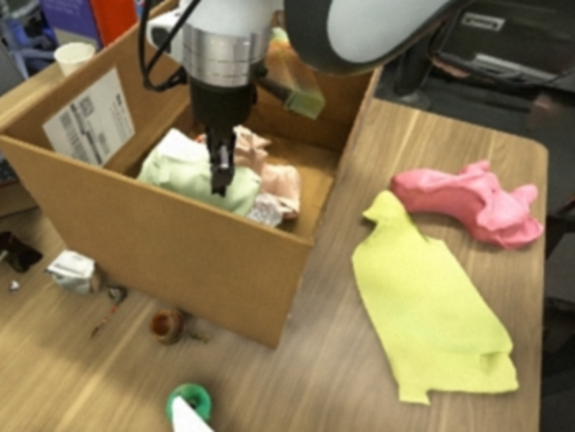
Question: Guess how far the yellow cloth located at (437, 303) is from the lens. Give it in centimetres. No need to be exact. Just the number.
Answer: 58

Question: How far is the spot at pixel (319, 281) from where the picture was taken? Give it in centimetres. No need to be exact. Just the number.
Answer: 57

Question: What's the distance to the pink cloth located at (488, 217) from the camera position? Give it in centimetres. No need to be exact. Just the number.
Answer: 64

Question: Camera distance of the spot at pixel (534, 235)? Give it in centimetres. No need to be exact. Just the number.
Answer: 67

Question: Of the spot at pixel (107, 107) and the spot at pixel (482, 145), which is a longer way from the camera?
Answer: spot at pixel (482, 145)

